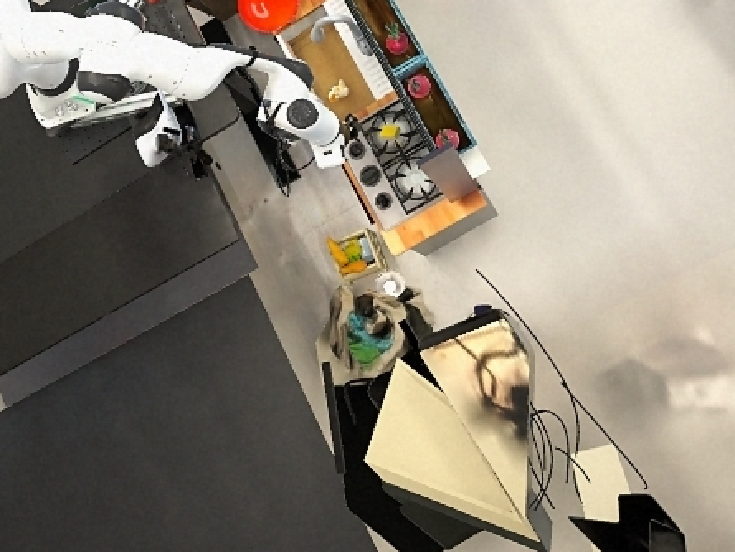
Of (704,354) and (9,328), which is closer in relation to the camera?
(9,328)

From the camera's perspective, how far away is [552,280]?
2619 millimetres

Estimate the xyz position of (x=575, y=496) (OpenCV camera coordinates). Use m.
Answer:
(0.642, 0.680, 2.559)

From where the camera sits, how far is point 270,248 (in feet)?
9.345

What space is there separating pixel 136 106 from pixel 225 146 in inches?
29.96

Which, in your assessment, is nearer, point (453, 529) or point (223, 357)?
point (453, 529)

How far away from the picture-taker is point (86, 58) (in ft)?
5.569

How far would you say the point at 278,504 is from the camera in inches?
109.25

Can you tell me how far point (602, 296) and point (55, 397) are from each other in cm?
195.9

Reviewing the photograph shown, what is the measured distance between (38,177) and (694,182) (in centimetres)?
194.4

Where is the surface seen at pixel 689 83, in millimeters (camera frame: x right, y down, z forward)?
(1004, -600, 2563)

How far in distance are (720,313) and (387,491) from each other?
1.157 m

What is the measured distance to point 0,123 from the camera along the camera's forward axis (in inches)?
91.30

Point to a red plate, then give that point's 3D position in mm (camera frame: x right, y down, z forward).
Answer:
(281,0), at (-240, -769, 2277)

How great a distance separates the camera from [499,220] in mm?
2671

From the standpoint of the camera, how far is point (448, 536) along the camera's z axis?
8.048 ft

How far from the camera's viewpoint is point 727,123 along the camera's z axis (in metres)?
2.529

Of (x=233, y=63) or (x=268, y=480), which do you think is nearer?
(x=233, y=63)
